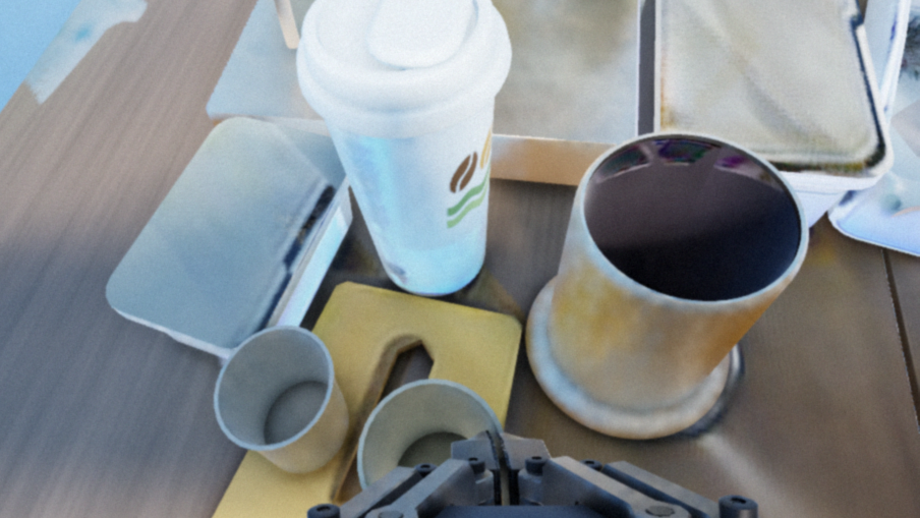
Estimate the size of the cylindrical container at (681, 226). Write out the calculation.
True span ≈ 15.8 cm
Opposite edges: (569, 416), (740, 144)
Apparent span = √((740 - 569)² + (416 - 144)²) = 321 px
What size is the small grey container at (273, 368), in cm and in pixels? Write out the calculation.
True span ≈ 7.7 cm
Opposite edges: (255, 332), (301, 473)
Apparent span = √((301 - 255)² + (473 - 332)²) = 148 px
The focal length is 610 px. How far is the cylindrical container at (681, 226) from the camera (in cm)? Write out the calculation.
Distance = focal length · true span / apparent span = 610 · 15.8 / 321 = 30.0 cm
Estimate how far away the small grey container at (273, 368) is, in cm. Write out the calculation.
Distance = focal length · true span / apparent span = 610 · 7.7 / 148 = 31.7 cm
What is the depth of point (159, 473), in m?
0.34
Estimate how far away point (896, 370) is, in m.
0.33
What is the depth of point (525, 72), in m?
0.41
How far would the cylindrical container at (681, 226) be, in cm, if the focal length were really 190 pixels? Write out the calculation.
Distance = focal length · true span / apparent span = 190 · 15.8 / 321 = 9.4 cm
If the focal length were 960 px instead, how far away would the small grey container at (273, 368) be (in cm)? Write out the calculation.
Distance = focal length · true span / apparent span = 960 · 7.7 / 148 = 49.9 cm
